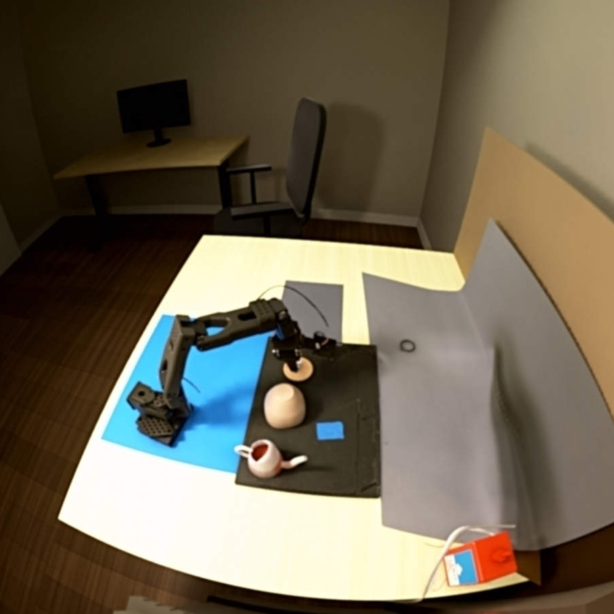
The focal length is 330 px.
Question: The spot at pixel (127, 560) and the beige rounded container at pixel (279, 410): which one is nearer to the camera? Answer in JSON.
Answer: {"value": "beige rounded container at pixel (279, 410)"}

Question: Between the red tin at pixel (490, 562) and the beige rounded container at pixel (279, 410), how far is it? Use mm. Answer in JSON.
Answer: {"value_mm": 434}

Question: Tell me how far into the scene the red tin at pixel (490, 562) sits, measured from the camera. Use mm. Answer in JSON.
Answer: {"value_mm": 311}

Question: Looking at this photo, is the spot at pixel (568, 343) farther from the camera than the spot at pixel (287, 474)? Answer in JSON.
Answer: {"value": false}

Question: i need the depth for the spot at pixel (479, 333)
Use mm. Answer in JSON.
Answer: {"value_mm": 756}

